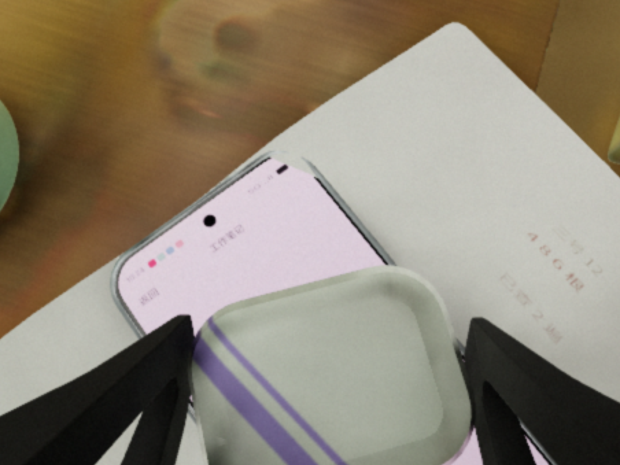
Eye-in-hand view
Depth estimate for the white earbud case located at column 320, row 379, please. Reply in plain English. I'd say 10.2cm.
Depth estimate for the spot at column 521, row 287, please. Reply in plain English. I'd say 15.2cm.
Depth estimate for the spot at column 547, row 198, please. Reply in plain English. I'd say 15.8cm.
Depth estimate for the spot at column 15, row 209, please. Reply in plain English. I'd say 17.7cm.
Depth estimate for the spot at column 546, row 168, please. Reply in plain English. I'd say 16.0cm.
